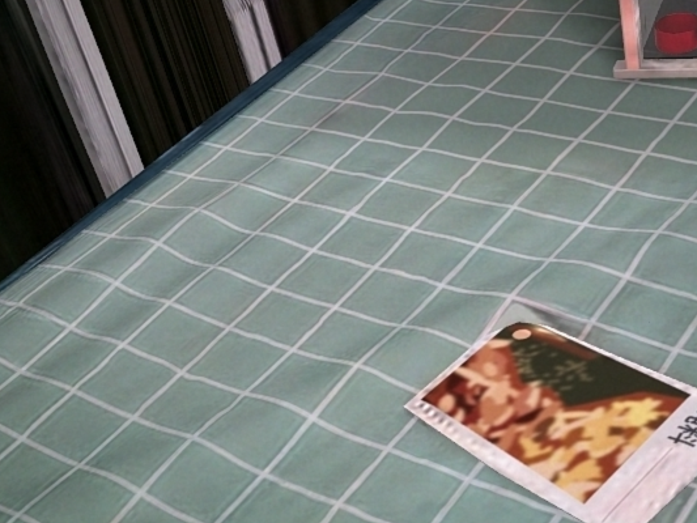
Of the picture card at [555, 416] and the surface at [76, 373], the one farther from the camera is the surface at [76, 373].
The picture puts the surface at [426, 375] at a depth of 611 millimeters.
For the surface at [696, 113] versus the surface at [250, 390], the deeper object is the surface at [696, 113].
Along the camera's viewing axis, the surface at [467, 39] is 904 millimeters out.
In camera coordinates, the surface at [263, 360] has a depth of 654 millimeters.
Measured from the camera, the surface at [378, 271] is 695 millimeters away.
